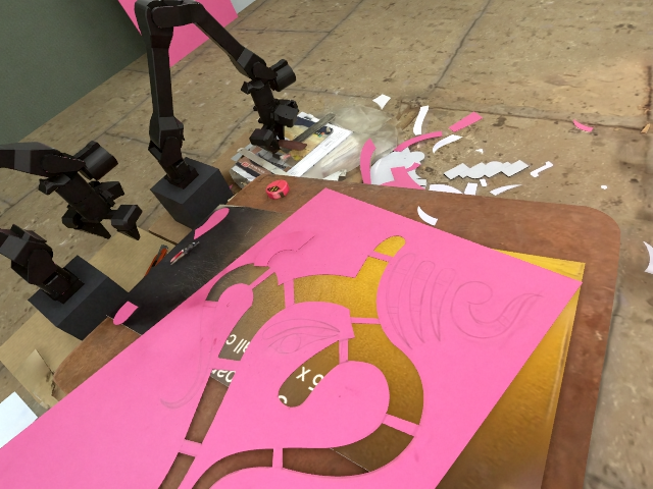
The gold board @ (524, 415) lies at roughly 41.1 cm from the camera.
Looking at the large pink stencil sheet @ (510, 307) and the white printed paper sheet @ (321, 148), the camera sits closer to the large pink stencil sheet.
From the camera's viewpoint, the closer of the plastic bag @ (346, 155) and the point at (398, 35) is the plastic bag @ (346, 155).
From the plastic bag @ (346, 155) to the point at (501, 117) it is 49.2 cm.
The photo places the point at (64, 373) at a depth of 68.3 cm.
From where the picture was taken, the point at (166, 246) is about 104.7 cm away.
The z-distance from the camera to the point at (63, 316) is 80.2 cm.
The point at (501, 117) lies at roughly 113.6 cm from the camera.
